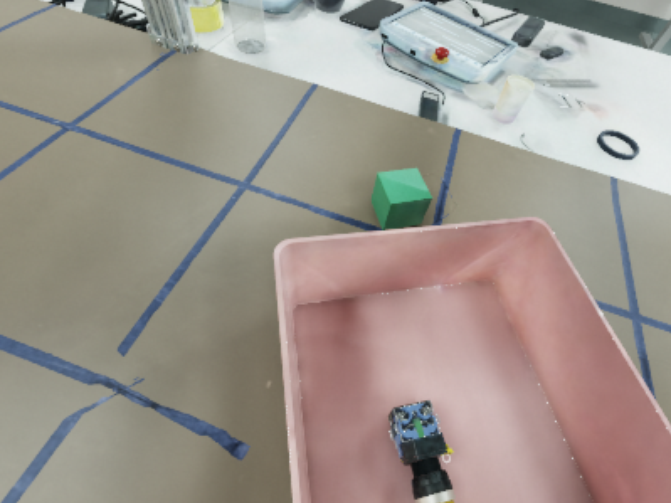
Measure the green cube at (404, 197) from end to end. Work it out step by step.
True size ~ 7.2 cm
Edge pixels: (371, 203), (430, 193)
Size in the image = sqrt((430 - 371)**2 + (203 - 193)**2) = 60 px
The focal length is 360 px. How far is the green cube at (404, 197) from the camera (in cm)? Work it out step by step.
Depth = focal length * true size / size in the image = 360 * 7.2 / 60 = 43.2 cm
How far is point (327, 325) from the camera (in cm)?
34.2
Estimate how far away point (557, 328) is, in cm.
31.2
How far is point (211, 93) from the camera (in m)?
0.534
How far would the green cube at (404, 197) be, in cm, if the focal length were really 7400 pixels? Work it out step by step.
Depth = focal length * true size / size in the image = 7400 * 7.2 / 60 = 888.0 cm
